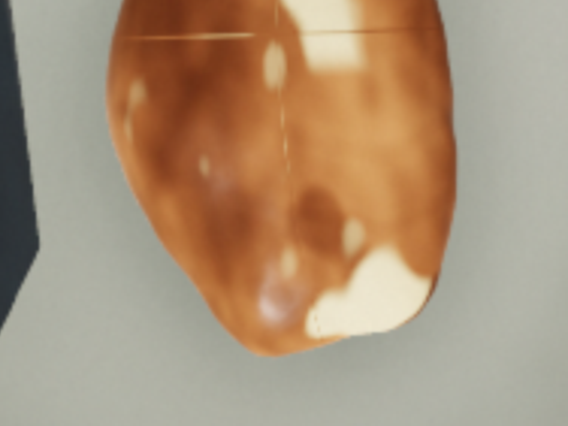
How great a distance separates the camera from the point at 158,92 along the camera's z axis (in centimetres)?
13.8

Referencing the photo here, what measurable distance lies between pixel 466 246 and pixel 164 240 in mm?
35

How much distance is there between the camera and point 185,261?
0.145m

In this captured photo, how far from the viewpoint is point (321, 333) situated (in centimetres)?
14.4

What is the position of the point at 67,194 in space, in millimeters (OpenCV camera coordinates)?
(-22, -2, 154)

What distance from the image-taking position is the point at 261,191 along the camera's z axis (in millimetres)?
139

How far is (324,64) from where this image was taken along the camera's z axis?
5.37 inches

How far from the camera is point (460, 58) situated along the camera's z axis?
0.157m

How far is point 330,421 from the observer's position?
0.524 feet

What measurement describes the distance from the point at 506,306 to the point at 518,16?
1.25 inches

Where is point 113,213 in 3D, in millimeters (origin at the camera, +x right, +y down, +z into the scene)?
(-18, 0, 154)

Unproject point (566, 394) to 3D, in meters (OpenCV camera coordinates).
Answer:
(0.031, 0.020, 0.160)

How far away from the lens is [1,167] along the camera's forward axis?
0.305 ft

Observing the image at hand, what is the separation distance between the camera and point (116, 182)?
0.154 metres
